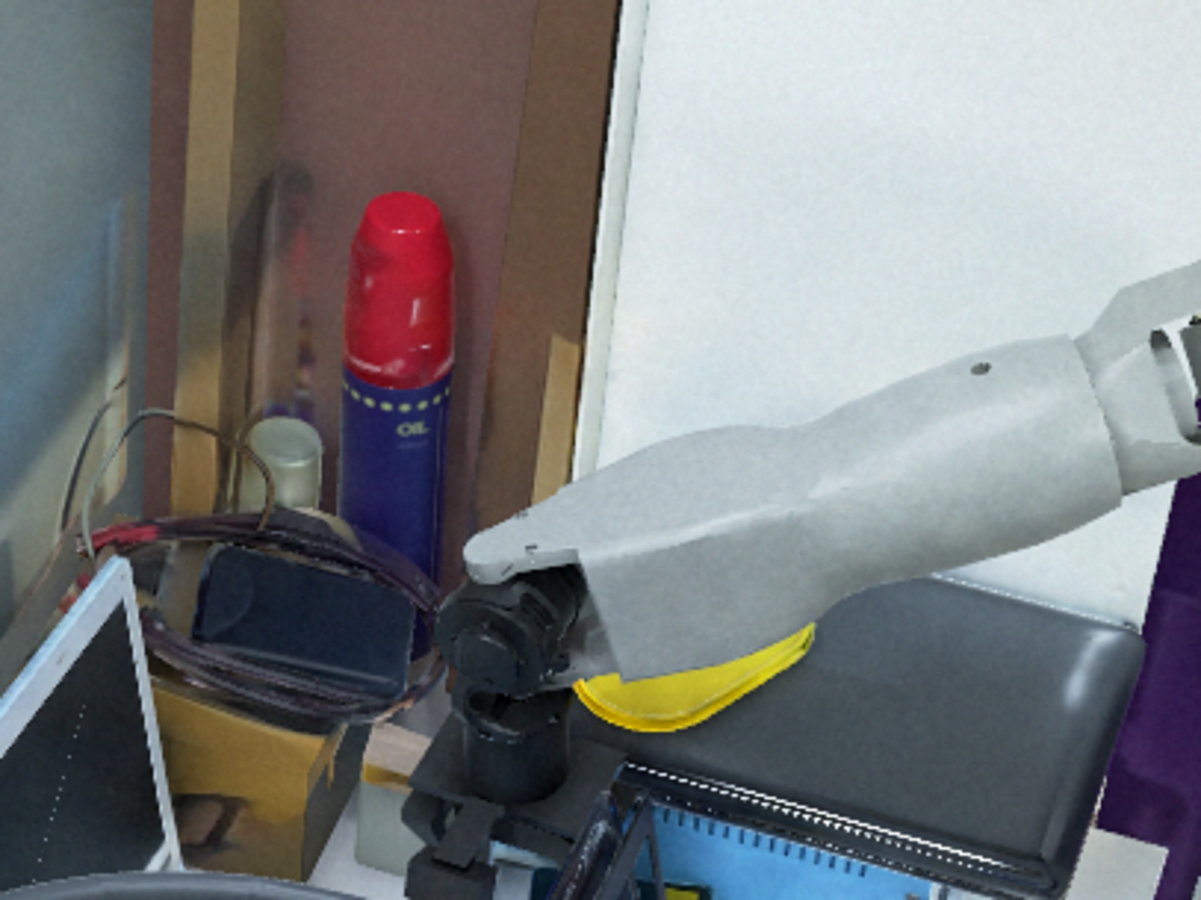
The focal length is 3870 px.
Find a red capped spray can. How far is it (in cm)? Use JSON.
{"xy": [414, 390], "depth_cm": 231.8}
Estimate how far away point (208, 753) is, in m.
2.25
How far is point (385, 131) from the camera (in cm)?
229.6
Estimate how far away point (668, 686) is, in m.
2.22
